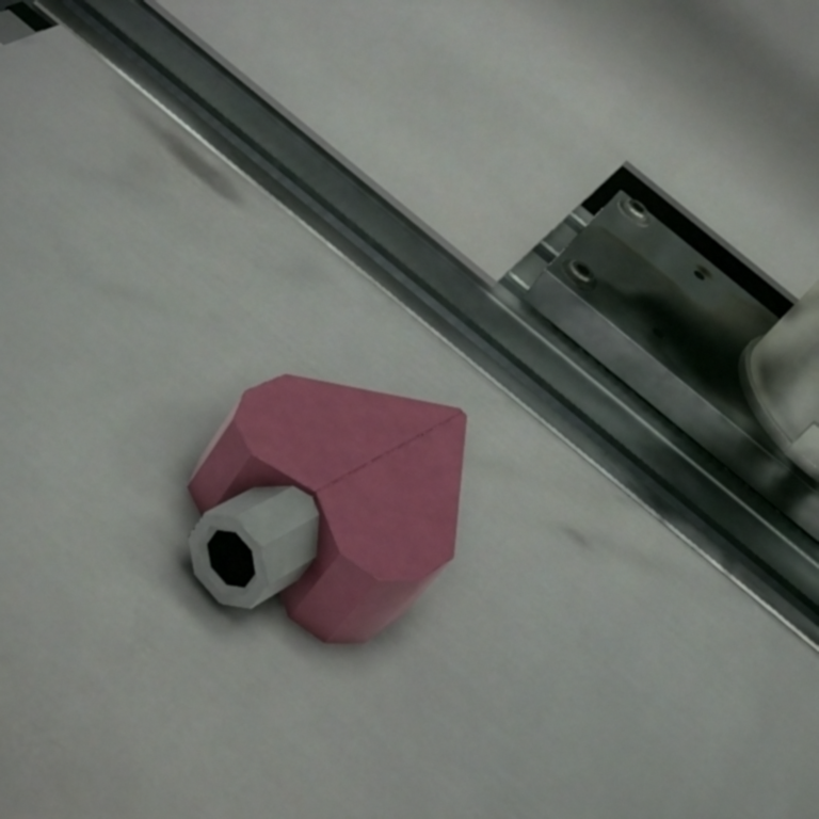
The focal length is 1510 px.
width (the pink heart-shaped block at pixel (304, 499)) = 60 millimeters
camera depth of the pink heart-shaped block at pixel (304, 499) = 315 millimeters
